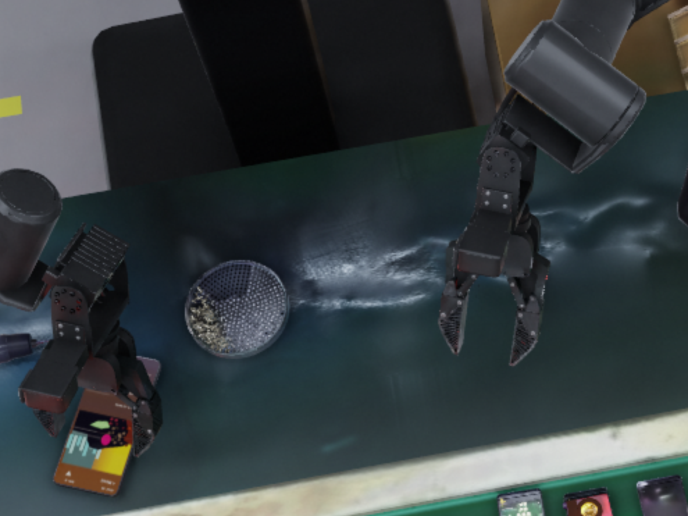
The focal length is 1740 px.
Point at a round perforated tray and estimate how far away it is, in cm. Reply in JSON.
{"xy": [243, 284], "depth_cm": 202.1}
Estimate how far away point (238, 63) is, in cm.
231.2
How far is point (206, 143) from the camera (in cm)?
266.3
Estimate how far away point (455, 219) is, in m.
2.06
